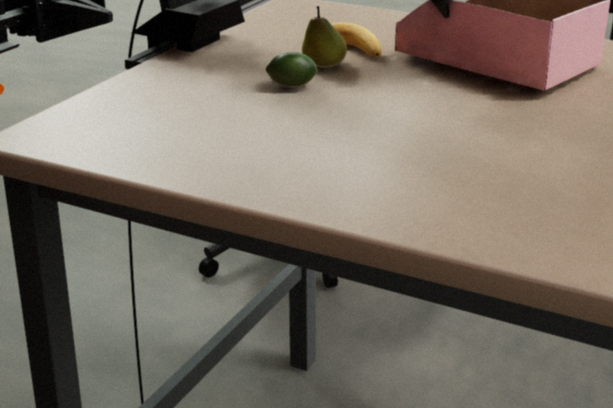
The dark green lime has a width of 0.07 metres.
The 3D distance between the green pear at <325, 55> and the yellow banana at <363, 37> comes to 0.12 metres.
